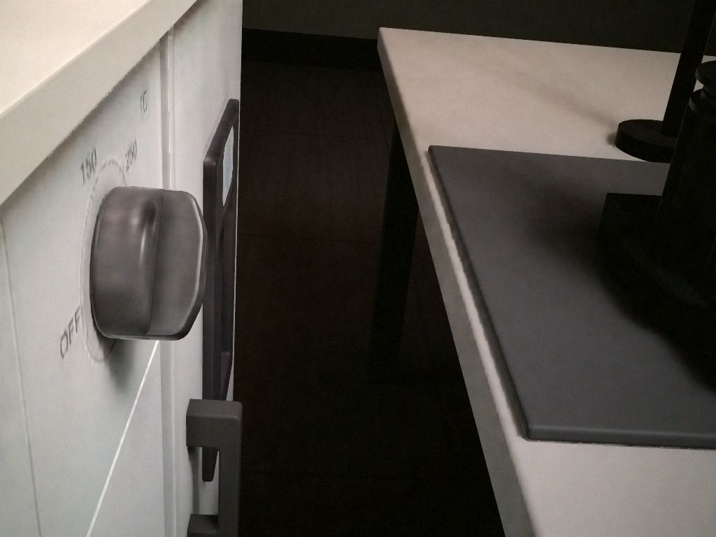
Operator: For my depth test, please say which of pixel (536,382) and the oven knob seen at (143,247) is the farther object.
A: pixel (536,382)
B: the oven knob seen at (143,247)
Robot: A
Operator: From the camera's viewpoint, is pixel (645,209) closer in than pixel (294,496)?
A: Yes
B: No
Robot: A
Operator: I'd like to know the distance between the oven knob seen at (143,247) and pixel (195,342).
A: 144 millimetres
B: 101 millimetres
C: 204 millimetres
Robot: C
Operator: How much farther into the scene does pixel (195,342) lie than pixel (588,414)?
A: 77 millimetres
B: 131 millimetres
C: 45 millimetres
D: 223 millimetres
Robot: B
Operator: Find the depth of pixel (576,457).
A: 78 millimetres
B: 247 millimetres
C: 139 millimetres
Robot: B
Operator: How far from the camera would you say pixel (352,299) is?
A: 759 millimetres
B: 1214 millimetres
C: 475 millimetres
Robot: B
